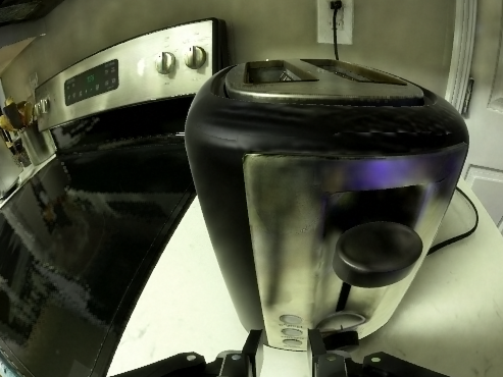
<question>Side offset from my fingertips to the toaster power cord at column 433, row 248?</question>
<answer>7.1 inches right</answer>
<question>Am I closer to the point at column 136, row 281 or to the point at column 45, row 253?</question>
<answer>the point at column 136, row 281</answer>
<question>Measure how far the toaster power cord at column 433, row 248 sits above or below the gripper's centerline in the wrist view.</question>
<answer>1.9 inches up</answer>
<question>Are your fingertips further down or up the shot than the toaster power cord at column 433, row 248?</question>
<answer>down</answer>
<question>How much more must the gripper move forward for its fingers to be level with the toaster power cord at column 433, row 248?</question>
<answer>about 4.8 inches</answer>
